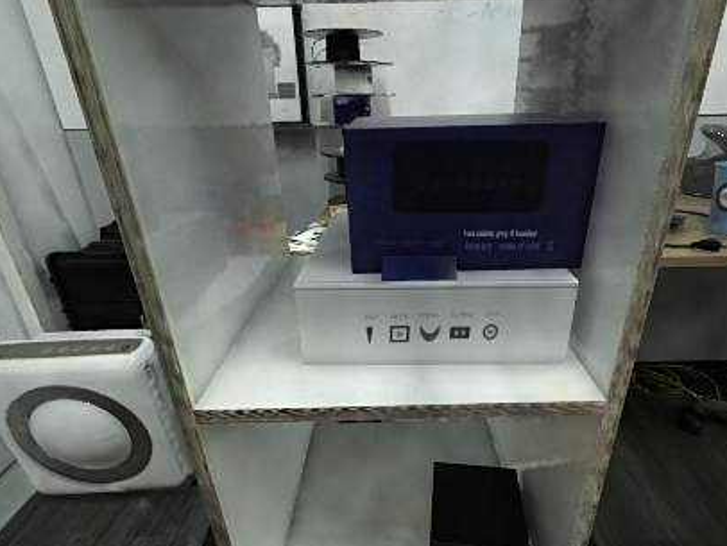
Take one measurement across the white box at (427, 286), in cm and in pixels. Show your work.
Actual size ~ 20.5 cm
Opposite edges: (294, 286), (577, 286)
Apparent size = 577 - 294 = 283 px
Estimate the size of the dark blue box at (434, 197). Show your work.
Actual size ~ 17.6 cm
Opposite edges: (347, 200), (594, 194)
Apparent size = sqrt((594 - 347)**2 + (200 - 194)**2) = 247 px
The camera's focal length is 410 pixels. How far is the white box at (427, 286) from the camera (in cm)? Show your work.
Distance from the camera = focal length * actual size / apparent size = 410 * 20.5 / 283 = 29.7 cm
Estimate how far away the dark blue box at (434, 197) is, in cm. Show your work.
Distance from the camera = focal length * actual size / apparent size = 410 * 17.6 / 247 = 29.2 cm
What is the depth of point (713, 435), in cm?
127.0
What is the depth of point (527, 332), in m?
0.309
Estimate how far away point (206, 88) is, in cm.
31.6
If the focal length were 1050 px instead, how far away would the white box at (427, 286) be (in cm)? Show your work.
Distance from the camera = focal length * actual size / apparent size = 1050 * 20.5 / 283 = 76.1 cm
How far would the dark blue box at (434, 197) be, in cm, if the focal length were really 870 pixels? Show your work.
Distance from the camera = focal length * actual size / apparent size = 870 * 17.6 / 247 = 62.0 cm
